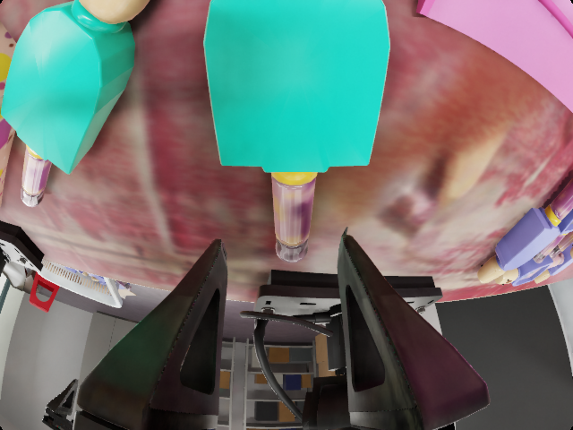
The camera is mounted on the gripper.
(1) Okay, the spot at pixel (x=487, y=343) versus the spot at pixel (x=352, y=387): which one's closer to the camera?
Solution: The spot at pixel (x=352, y=387) is nearer the lens.
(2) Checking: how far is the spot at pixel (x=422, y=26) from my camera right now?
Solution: 66 mm, roughly.
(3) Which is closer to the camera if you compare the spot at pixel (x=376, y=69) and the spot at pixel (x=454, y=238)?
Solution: The spot at pixel (x=376, y=69) is nearer the lens.
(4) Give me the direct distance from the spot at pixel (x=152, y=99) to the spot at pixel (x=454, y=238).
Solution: They're about 237 mm apart.
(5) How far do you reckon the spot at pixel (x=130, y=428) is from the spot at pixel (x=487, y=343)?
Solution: It's about 1827 mm.
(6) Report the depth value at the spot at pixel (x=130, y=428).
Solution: Approximately 27 mm.
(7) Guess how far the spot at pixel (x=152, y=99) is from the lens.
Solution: It's roughly 91 mm from the lens.
